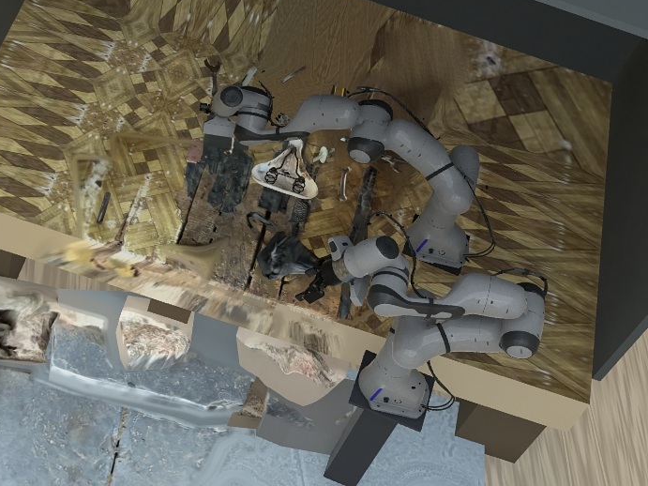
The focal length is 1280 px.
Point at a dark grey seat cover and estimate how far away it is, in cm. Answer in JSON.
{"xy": [275, 263], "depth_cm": 410.8}
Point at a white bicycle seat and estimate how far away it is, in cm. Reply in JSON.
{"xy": [299, 174], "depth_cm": 434.7}
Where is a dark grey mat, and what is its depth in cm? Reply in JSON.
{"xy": [237, 156], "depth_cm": 434.6}
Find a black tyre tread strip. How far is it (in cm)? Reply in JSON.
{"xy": [300, 216], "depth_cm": 425.6}
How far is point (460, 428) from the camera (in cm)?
451.2
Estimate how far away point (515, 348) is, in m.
3.438
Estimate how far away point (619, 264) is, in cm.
425.5
